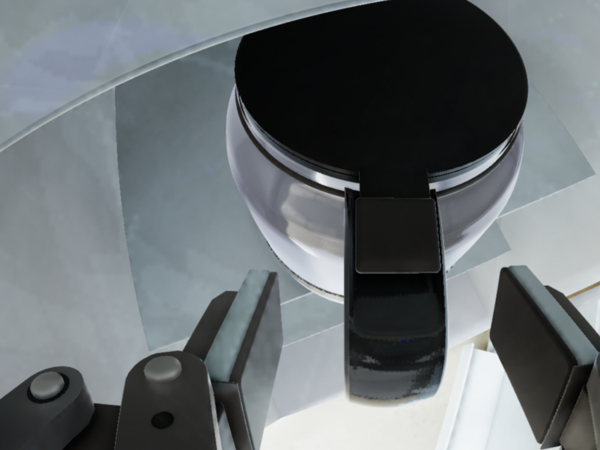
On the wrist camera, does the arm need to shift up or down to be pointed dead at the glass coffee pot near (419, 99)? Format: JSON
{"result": "up"}
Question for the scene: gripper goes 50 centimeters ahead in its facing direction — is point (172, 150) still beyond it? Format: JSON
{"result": false}
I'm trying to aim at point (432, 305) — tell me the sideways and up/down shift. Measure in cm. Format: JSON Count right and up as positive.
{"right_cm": 1.4, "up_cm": -0.9}
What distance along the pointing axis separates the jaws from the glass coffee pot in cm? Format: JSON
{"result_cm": 4.9}
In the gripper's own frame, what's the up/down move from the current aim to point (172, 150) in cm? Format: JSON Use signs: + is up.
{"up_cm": 1.7}
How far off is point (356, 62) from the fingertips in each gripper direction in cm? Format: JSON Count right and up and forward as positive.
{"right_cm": -0.8, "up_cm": 6.2, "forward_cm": 5.9}
